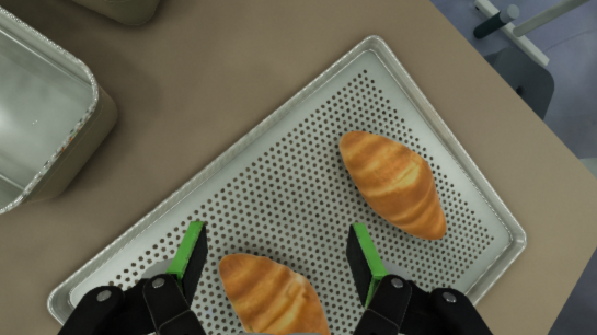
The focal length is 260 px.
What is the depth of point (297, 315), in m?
0.22
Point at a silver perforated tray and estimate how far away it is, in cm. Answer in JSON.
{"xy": [147, 235], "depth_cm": 24.2}
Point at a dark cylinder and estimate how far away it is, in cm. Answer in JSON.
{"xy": [480, 34], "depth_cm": 135.3}
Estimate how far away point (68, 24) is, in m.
0.24
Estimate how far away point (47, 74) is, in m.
0.23
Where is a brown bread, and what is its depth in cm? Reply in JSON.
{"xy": [393, 171], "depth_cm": 24.1}
